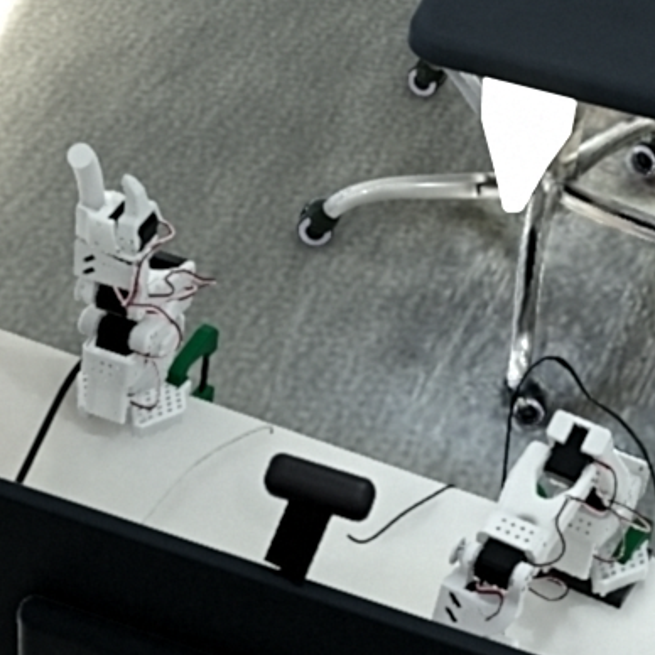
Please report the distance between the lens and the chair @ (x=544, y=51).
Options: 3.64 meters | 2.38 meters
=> 3.64 meters
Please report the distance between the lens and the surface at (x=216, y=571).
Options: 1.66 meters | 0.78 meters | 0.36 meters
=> 1.66 meters
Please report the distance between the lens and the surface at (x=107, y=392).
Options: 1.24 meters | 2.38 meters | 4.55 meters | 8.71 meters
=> 2.38 meters
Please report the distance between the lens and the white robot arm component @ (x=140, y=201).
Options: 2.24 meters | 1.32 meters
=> 2.24 meters
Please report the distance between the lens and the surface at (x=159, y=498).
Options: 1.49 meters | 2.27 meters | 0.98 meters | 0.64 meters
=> 2.27 meters
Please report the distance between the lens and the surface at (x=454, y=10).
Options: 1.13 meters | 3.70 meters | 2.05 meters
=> 3.70 meters
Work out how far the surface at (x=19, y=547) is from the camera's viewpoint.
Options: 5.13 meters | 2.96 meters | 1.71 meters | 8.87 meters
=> 1.71 meters
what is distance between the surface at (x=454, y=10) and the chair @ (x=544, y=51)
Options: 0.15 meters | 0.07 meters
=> 0.15 meters
